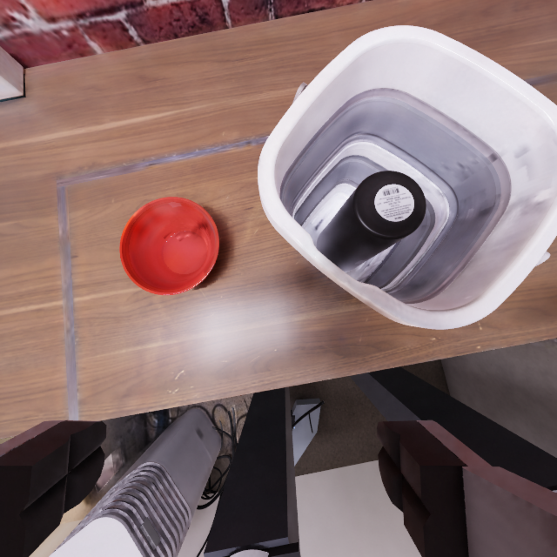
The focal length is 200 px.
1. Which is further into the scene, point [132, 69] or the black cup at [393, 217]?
I think point [132, 69].
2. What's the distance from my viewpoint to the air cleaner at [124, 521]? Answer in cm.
59.3 centimetres or so.
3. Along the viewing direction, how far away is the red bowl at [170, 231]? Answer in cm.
The camera is 36.1 centimetres from the red bowl at [170, 231].
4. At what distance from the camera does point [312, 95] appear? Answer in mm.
Roughly 171 millimetres.
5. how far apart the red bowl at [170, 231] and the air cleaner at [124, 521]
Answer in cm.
It comes to 90.0 centimetres.
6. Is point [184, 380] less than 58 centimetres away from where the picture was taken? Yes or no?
Yes
